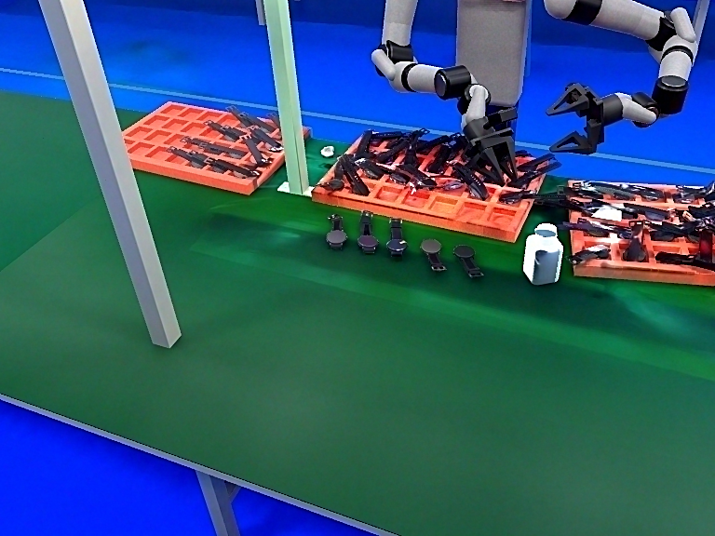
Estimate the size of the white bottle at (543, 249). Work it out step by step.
Physical size ≈ 12.4 cm
Edges: (539, 284), (547, 223)
Apparent size = √((547 - 539)² + (284 - 223)²) = 62 px
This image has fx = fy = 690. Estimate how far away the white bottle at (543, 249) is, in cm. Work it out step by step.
Distance from the camera = focal length × physical size / apparent size = 690 × 12.4 / 62 = 138.0 cm
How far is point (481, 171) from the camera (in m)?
1.387
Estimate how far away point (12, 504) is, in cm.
189.9
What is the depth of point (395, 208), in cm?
158.8
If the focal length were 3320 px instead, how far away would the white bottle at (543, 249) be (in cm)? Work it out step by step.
Distance from the camera = focal length × physical size / apparent size = 3320 × 12.4 / 62 = 664.0 cm
